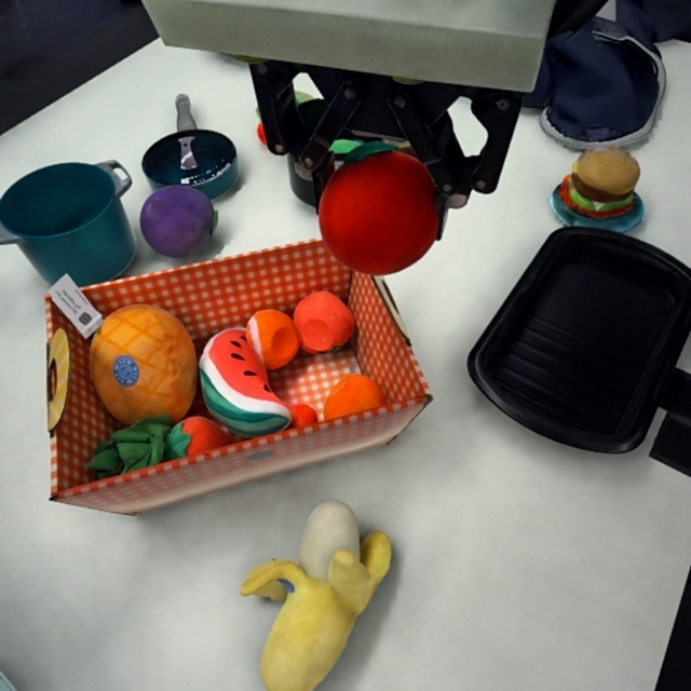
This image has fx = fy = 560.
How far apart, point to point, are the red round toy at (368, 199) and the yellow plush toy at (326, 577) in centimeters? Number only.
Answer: 24.2
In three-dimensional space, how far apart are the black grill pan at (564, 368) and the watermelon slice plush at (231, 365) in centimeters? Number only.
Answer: 30.1
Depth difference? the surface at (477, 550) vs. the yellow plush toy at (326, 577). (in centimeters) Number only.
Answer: 5.9
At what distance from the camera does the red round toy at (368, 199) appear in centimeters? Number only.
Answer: 31.7
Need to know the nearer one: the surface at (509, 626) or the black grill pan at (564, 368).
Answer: surface at (509, 626)
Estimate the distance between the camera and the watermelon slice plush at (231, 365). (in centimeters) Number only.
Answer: 45.4
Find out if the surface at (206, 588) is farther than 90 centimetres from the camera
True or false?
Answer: False
